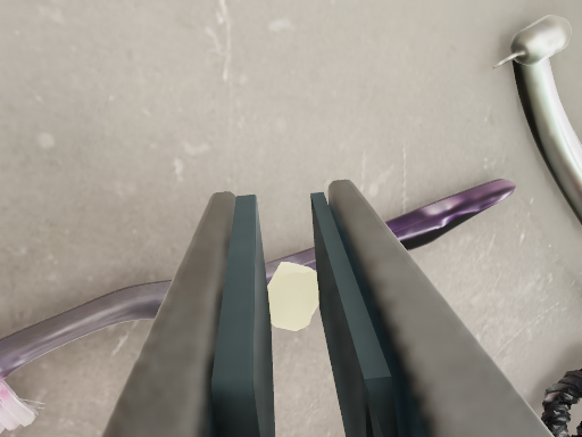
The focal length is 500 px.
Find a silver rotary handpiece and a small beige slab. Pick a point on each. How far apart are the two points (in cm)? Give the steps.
Silver rotary handpiece: pixel (533, 42), depth ≈ 15.4 cm
Small beige slab: pixel (299, 287), depth ≈ 8.0 cm
Gap in the image plane ≈ 9.7 cm
Depth gap = 15.4 - 8.0 = 7.4 cm
Straight-line distance = sqrt(gap in the image plane^2 + depth gap^2) = sqrt(9.7^2 + 7.4^2) = 12.2 cm
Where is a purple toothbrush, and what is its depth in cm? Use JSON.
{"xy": [23, 341], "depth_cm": 11.3}
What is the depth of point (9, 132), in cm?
11.1
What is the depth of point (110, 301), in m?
0.12
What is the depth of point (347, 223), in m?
0.06
